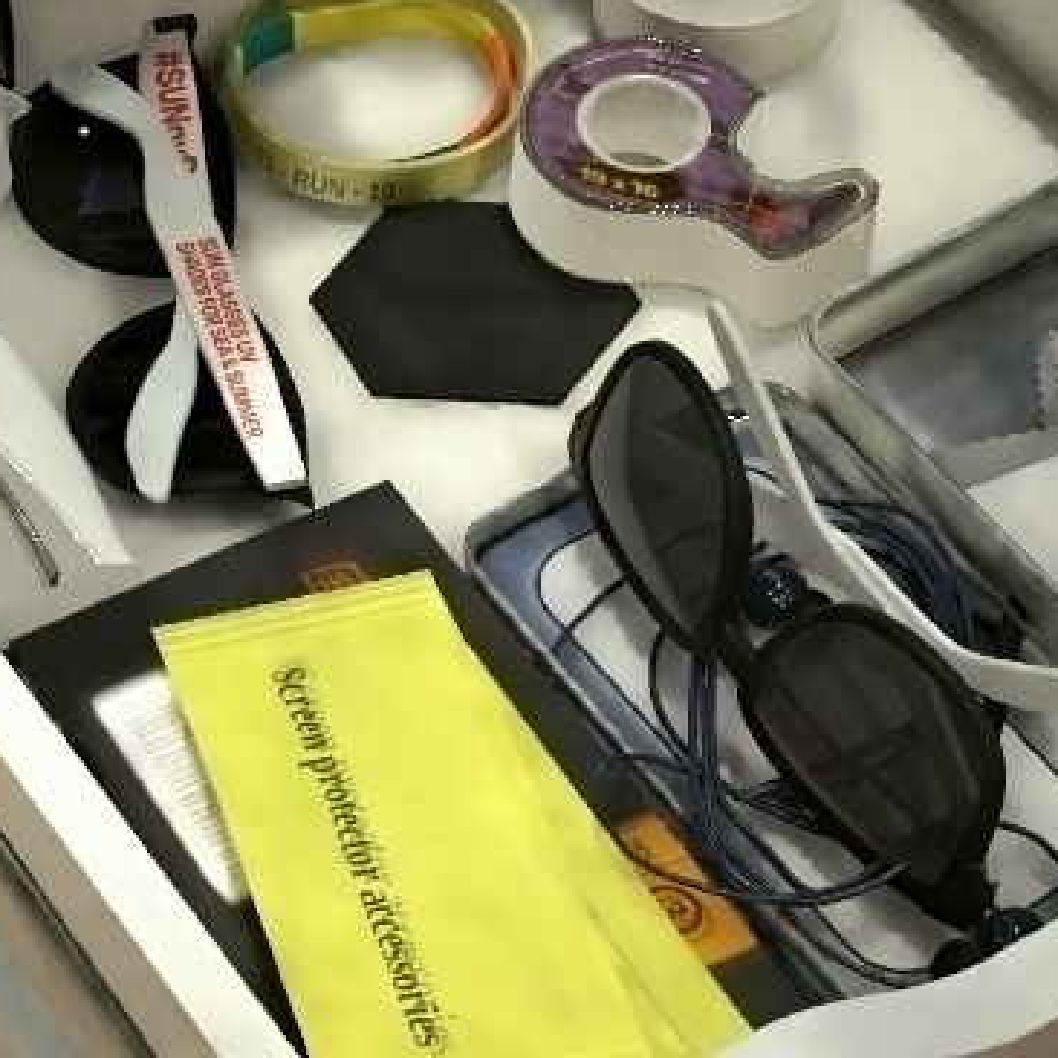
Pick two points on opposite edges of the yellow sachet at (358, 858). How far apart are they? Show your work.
Actual size ≈ 6.1 cm
Edges: (254, 897), (537, 792)
Size in pixels = sqrt((537 - 254)^2 + (897 - 792)^2) = 302 px
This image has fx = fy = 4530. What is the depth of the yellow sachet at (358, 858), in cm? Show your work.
Depth = focal length * actual size / size in pixels = 4530 * 6.1 / 302 = 91.5 cm
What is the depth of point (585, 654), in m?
0.910
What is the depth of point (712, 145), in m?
0.969
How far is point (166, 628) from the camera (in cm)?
90.1
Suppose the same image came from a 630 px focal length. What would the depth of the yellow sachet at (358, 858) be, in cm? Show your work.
Depth = focal length * actual size / size in pixels = 630 * 6.1 / 302 = 12.7 cm
